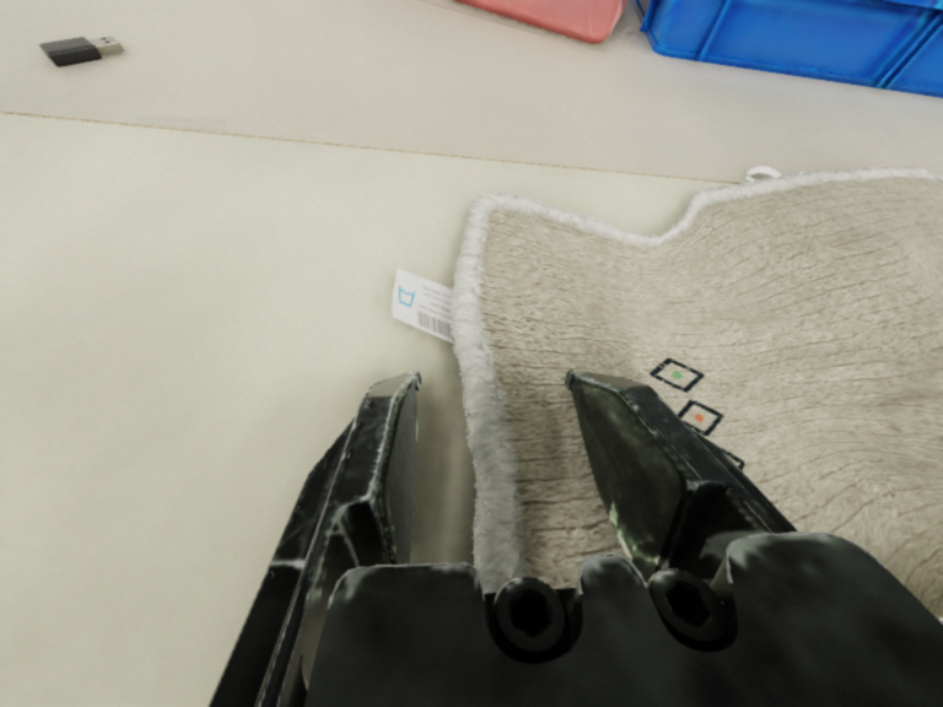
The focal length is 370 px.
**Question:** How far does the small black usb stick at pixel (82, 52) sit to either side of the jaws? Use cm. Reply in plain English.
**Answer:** For the small black usb stick at pixel (82, 52): 21.9 cm to the left.

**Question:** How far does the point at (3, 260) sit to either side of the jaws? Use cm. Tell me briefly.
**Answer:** For the point at (3, 260): 17.0 cm to the left.

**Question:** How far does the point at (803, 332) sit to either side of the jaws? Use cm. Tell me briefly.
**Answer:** For the point at (803, 332): 10.8 cm to the right.

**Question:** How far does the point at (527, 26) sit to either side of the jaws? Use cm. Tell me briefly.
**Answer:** For the point at (527, 26): 5.8 cm to the right.

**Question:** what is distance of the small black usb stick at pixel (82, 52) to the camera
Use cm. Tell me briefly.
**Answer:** Depth: 21.1 cm.

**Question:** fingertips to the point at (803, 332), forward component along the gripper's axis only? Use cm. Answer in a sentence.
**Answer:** I'd say 2.1 cm.

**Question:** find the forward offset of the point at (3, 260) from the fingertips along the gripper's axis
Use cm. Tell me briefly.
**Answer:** Close to 5.2 cm.

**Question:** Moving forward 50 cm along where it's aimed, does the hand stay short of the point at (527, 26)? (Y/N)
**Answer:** N

